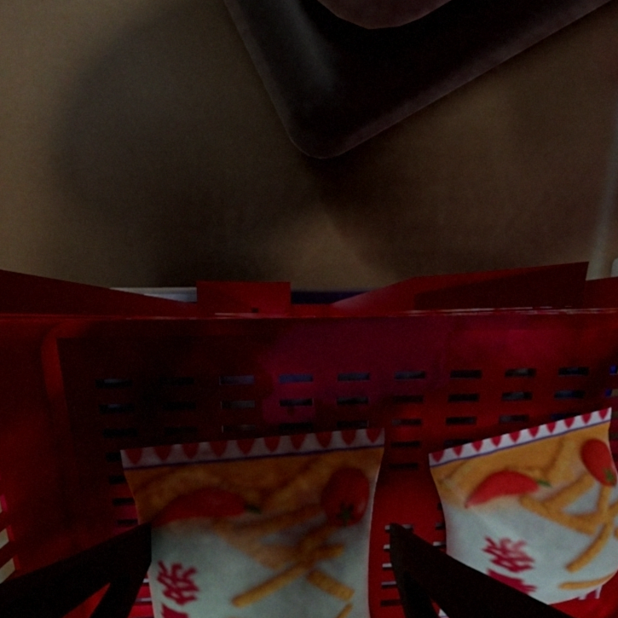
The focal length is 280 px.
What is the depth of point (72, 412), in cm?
11.7
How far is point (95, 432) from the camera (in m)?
0.119
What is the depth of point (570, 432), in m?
0.126
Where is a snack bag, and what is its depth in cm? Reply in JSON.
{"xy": [260, 577], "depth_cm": 9.8}
